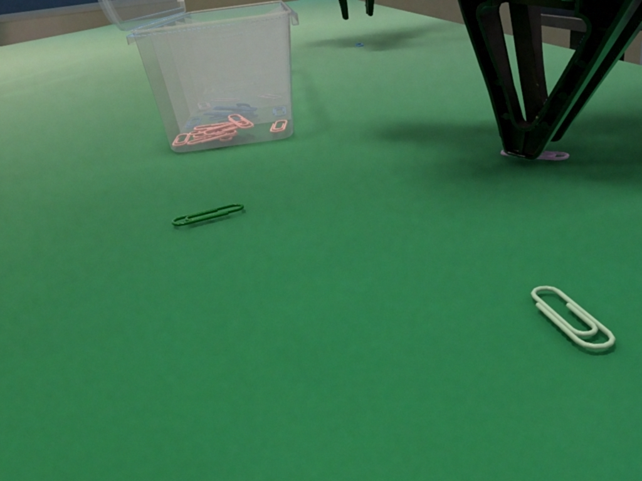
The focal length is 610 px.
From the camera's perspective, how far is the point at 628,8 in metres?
0.192

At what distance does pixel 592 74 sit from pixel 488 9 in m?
0.044

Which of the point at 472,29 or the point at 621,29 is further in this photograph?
the point at 472,29

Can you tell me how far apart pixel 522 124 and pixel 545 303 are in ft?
0.384

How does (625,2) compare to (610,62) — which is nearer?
(625,2)

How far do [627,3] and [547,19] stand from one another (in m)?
0.614

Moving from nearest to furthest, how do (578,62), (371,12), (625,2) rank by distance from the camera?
(625,2), (578,62), (371,12)

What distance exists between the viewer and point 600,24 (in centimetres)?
20.6

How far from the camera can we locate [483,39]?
0.235 metres

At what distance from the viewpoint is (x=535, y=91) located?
10.21 inches

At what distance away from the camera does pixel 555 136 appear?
261mm

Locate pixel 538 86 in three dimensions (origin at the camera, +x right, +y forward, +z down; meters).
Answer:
(0.092, 0.258, -0.065)

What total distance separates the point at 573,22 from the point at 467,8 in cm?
52.2

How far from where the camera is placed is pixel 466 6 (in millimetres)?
225

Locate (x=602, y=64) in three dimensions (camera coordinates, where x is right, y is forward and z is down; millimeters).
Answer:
(110, 239, -69)

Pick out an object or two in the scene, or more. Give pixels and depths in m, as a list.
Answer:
- dark green paper clip (195, 215): 0.233 m
- clear compartment box (213, 78): 0.317 m

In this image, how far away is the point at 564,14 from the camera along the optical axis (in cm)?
70.9

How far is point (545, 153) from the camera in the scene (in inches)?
9.99
